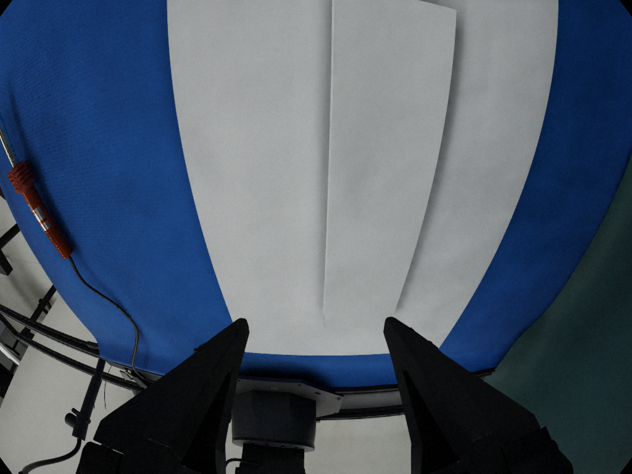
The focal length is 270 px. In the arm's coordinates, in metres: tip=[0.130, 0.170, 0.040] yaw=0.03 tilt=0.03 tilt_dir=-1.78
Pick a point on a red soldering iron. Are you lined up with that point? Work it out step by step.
Red soldering iron: at (31, 197)
Spot straight below the gripper: (317, 232)
Offset right in the picture: about -0.269 m
Offset up in the picture: about 0.041 m
Picture right, in the arm's axes = (cos(yaw), sin(yaw)) = (cos(0.03), sin(0.03)) = (1.000, 0.030)
Picture up, in the arm's axes = (-sin(yaw), cos(yaw)) = (-0.030, 1.000)
Move = offset right * picture right + offset up * picture up = -0.269 * (1.000, 0.030) + 0.041 * (-0.030, 1.000) = (-0.270, 0.033) m
New position = tip + move = (0.130, 0.170) + (-0.270, 0.033) = (-0.140, 0.203) m
Length of the move = sqrt((-0.270)^2 + 0.033^2) = 0.272 m
Lined up (within 0.02 m)? 0.272 >= 0.02, so no
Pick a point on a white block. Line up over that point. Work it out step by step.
White block: at (390, 165)
Spot straight below the gripper: (317, 232)
Offset right in the picture: about 0.037 m
Offset up in the picture: about 0.053 m
Picture right, in the arm's axes = (cos(yaw), sin(yaw)) = (cos(0.03), sin(0.03)) = (1.000, 0.030)
Picture up, in the arm's axes = (-sin(yaw), cos(yaw)) = (-0.030, 1.000)
Move = offset right * picture right + offset up * picture up = 0.037 * (1.000, 0.030) + 0.053 * (-0.030, 1.000) = (0.035, 0.054) m
New position = tip + move = (0.130, 0.170) + (0.035, 0.054) = (0.165, 0.224) m
Length of the move = sqrt(0.035^2 + 0.054^2) = 0.064 m
Lined up before moving (within 0.02 m)? 0.064 >= 0.02, so no
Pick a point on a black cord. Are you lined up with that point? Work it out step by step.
Black cord: at (136, 344)
Spot straight below the gripper: (317, 232)
Offset right in the picture: about -0.250 m
Offset up in the picture: about -0.197 m
Picture right, in the arm's axes = (cos(yaw), sin(yaw)) = (cos(0.03), sin(0.03)) = (1.000, 0.030)
Picture up, in the arm's axes = (-sin(yaw), cos(yaw)) = (-0.030, 1.000)
Move = offset right * picture right + offset up * picture up = -0.250 * (1.000, 0.030) + (-0.197) * (-0.030, 1.000) = (-0.244, -0.205) m
New position = tip + move = (0.130, 0.170) + (-0.244, -0.205) = (-0.114, -0.035) m
Length of the move = sqrt((-0.244)^2 + (-0.205)^2) = 0.319 m
Lined up (within 0.02 m)? 0.319 >= 0.02, so no
